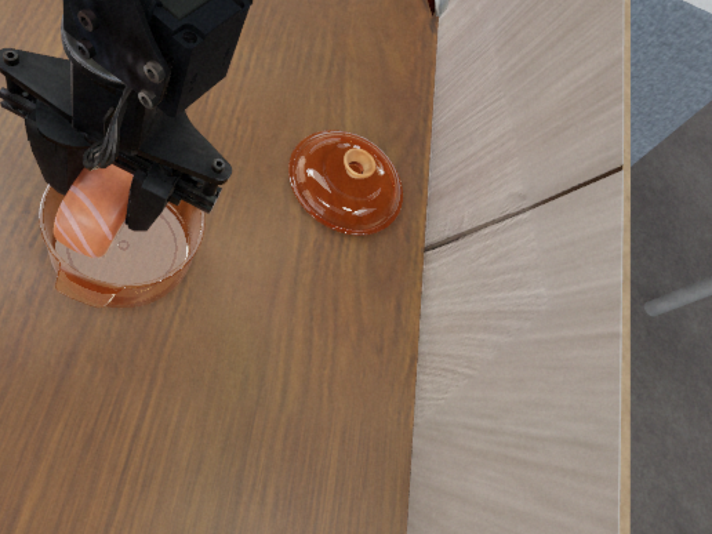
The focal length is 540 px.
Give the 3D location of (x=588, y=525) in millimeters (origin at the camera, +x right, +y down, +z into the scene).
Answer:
(79, 89, 203)

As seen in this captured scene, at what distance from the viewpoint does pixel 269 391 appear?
0.309 m

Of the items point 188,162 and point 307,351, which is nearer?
point 188,162

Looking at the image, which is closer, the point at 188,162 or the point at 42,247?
the point at 188,162

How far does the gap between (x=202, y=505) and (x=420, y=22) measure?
1.442ft

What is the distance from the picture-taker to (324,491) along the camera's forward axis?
29.9cm

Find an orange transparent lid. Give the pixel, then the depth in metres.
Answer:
(322, 174), 0.366 metres

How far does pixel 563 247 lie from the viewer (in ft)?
0.846

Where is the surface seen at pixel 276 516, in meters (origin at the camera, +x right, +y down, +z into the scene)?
(-0.042, 0.130, 0.284)

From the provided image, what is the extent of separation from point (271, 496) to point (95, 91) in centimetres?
21.6

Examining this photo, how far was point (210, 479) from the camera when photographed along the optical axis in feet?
0.909

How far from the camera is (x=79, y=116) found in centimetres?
19.7

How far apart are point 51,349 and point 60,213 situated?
0.076 metres

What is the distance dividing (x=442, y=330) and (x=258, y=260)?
0.121 m

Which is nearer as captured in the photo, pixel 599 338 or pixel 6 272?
pixel 599 338

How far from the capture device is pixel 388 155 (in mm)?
421

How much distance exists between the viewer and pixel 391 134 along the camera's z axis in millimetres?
431

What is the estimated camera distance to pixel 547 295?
0.849 ft
